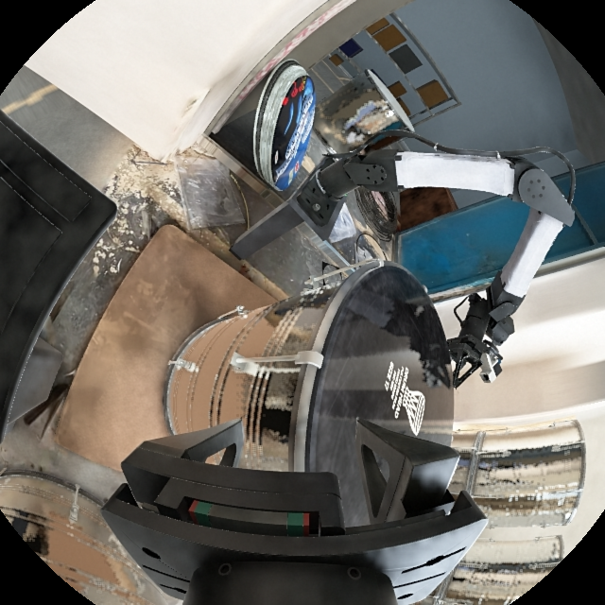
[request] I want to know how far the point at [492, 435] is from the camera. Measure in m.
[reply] 0.719m from the camera.
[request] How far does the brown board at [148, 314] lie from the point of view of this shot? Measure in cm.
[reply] Around 48.5cm.
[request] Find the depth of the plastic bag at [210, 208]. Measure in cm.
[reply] The depth is 65.0cm.
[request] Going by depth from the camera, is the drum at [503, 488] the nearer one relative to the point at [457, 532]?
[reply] no
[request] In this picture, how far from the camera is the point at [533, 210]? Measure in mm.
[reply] Maybe 284mm.
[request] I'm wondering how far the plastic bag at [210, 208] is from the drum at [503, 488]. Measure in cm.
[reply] That's roughly 131.6cm.
